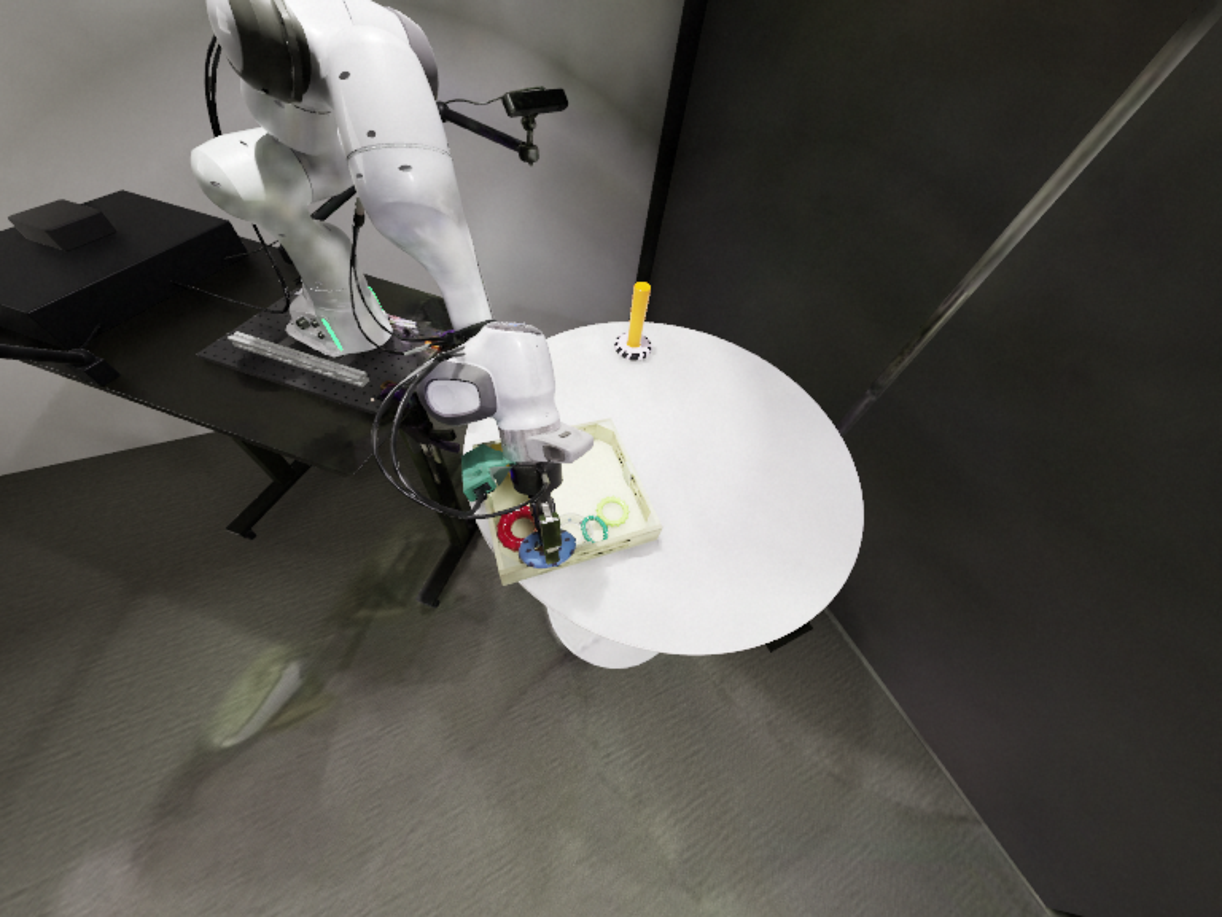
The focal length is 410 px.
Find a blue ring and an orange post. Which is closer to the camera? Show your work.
Blue ring: at (567, 546), depth ≈ 66.7 cm
Orange post: at (630, 347), depth ≈ 108.8 cm
Compare the depths: 66.7 < 108.8
Closer to the camera: blue ring
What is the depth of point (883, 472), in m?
1.42
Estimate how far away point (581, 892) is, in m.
1.23
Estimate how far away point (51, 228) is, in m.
0.91
